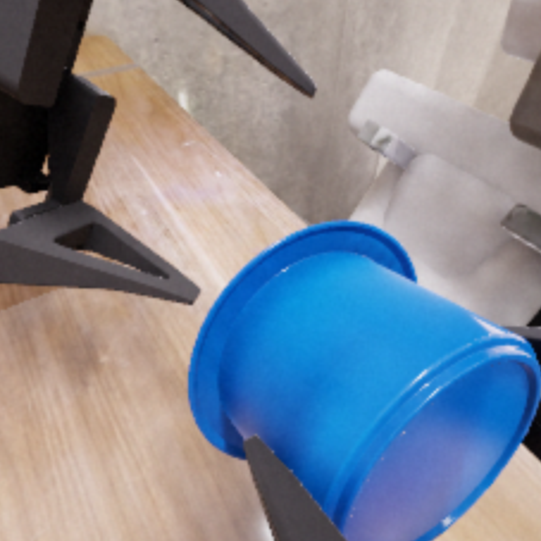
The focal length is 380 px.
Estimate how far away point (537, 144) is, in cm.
35.7
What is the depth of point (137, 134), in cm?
51.9
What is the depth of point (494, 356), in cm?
6.4
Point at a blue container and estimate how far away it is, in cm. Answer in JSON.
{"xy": [401, 449], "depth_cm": 6.6}
